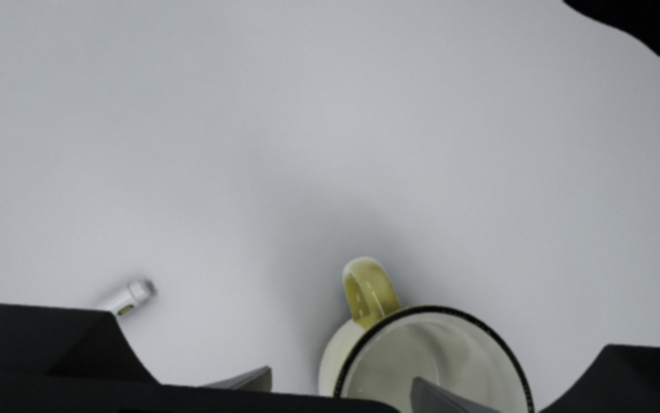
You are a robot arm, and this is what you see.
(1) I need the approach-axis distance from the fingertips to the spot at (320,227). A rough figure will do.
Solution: 5 inches
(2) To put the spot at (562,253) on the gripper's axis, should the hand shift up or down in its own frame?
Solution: Down
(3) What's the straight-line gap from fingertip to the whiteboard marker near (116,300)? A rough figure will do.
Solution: 6 inches
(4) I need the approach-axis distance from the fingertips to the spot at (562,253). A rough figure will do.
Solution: 6 inches
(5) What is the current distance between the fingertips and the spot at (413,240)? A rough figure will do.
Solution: 6 inches
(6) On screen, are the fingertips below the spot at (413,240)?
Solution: Yes
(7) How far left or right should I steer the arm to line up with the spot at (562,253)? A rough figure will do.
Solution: Right 7 inches
